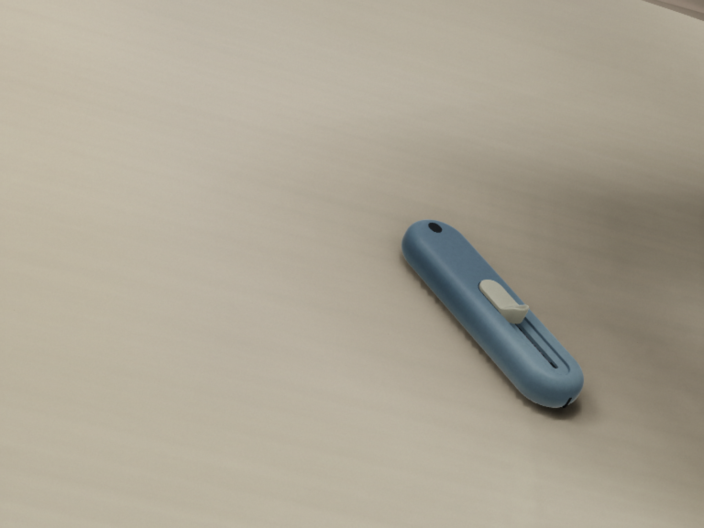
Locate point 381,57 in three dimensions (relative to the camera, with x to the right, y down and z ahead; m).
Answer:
(0.014, -0.097, 1.104)

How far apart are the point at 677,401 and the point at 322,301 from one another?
161mm

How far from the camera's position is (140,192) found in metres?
0.940

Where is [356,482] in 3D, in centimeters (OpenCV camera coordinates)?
(0.2, 8.0, 85.3)

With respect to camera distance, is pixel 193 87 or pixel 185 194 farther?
pixel 193 87

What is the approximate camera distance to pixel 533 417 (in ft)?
3.046

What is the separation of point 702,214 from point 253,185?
0.247 metres

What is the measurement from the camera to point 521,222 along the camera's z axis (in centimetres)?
103.9

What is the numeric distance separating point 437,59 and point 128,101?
0.194m

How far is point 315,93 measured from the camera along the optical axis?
3.459ft

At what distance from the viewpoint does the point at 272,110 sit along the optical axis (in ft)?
3.375

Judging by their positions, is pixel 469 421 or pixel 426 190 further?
pixel 426 190

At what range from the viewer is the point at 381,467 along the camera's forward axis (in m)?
0.866

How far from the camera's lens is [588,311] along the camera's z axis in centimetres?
100.5

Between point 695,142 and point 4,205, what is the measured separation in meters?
0.406

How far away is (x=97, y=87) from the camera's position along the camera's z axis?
38.85 inches

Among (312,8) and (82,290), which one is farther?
(312,8)
